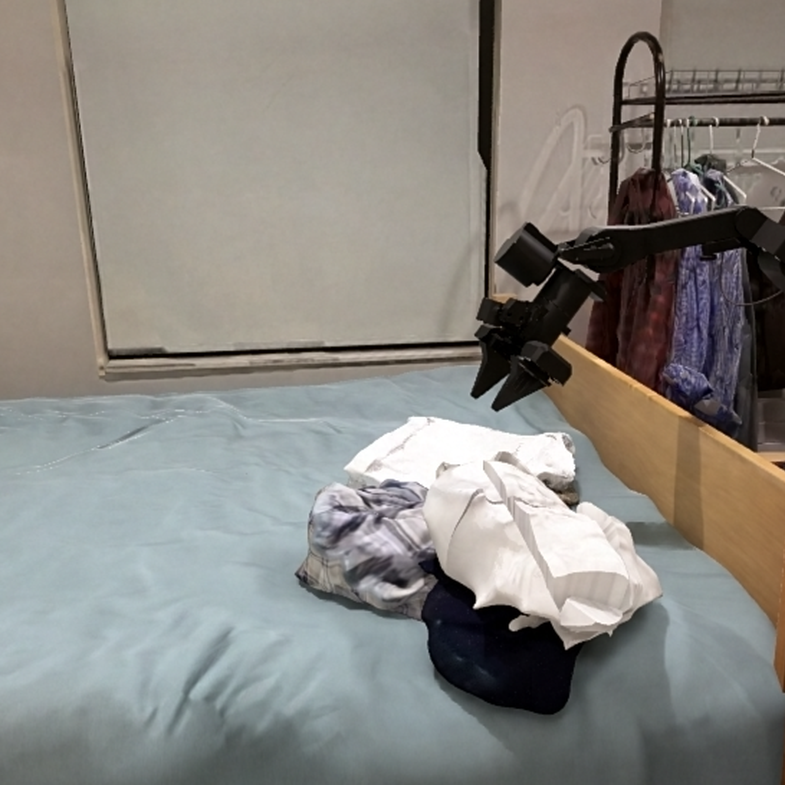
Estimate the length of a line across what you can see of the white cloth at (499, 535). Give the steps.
Physical size ≈ 26.4 cm
Edges: (428, 491), (630, 616)
Apparent size = sqrt((630 - 428)^2 + (616 - 491)^2) = 238 px
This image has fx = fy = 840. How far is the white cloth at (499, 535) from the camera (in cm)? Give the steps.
Depth = focal length * physical size / apparent size = 840 * 26.4 / 238 = 93.2 cm
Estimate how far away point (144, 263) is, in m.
2.61
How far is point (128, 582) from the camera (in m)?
1.13
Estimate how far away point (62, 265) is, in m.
2.52
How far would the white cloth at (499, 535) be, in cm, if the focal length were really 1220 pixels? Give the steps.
Depth = focal length * physical size / apparent size = 1220 * 26.4 / 238 = 135.3 cm
